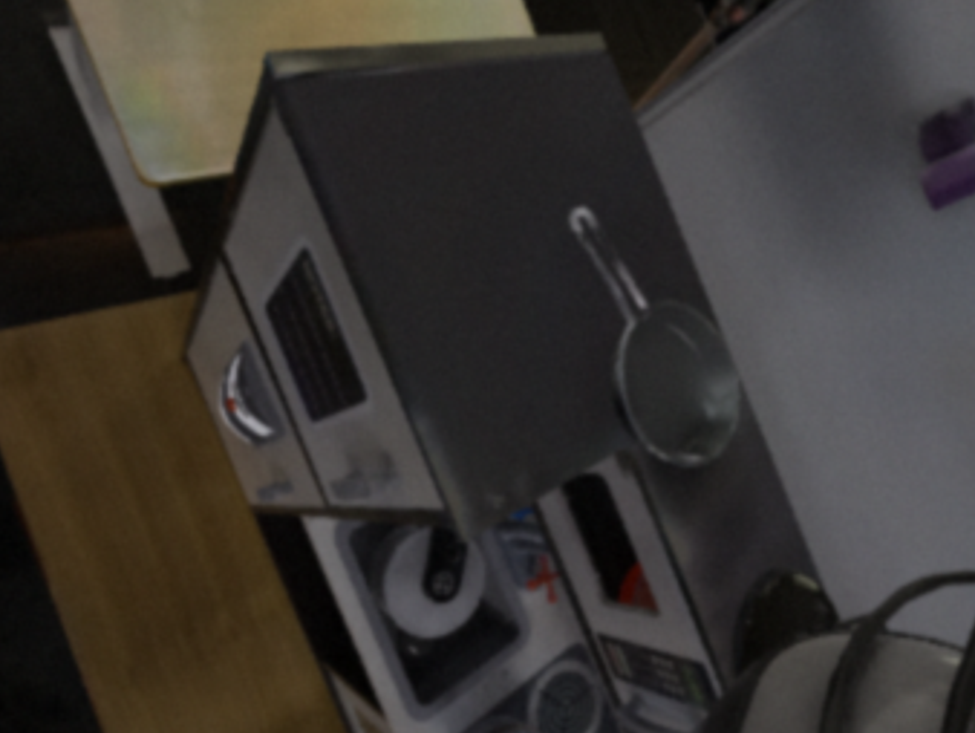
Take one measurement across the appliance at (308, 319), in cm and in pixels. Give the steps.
Real span ≈ 27.3 cm
Endpoints: (250, 179), (387, 507)
Span in pixels = √((387 - 250)² + (507 - 179)²) = 355 px
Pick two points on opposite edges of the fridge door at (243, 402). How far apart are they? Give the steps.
Real span ≈ 27.3 cm
Endpoints: (204, 310), (287, 504)
Span in pixels = √((287 - 204)² + (504 - 310)²) = 211 px
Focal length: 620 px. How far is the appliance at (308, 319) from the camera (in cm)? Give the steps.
Distance = focal length × real span / span in pixels = 620 × 27.3 / 355 = 47.7 cm
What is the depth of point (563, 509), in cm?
56.6
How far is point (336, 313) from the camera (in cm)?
42.2
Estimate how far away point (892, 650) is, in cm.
17.0
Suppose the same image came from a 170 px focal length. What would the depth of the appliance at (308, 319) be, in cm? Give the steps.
Distance = focal length × real span / span in pixels = 170 × 27.3 / 355 = 13.1 cm
